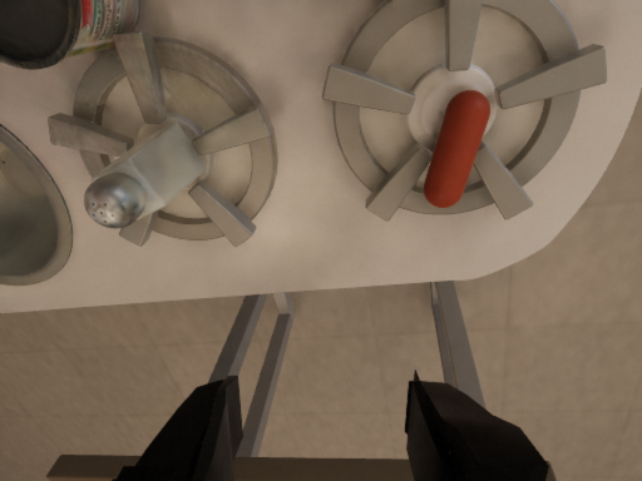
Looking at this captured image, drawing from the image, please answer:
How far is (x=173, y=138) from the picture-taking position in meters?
0.232

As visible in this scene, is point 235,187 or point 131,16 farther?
point 235,187

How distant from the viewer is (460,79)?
0.210 m

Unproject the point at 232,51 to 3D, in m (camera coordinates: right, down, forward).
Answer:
(-0.050, -0.107, 0.229)

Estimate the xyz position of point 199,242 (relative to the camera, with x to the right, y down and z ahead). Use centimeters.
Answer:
(-9.1, 0.1, 30.2)

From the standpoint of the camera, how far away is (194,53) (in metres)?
0.223

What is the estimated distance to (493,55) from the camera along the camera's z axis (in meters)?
0.212

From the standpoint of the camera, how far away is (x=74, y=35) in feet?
0.583

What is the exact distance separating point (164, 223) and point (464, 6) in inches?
8.84

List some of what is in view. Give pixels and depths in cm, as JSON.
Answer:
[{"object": "silver-capped container", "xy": [179, 165], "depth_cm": 22.9}, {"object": "toy sausage", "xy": [457, 119], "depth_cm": 20.1}]

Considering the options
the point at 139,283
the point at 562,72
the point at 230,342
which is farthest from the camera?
the point at 230,342

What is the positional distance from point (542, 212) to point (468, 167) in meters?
0.081

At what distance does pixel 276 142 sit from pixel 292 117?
0.019 meters

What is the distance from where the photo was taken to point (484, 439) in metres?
0.087

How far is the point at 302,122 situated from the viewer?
0.245 metres

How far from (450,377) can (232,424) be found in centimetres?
69.0

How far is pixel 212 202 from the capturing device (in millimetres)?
256

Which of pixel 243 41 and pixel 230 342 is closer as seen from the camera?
pixel 243 41
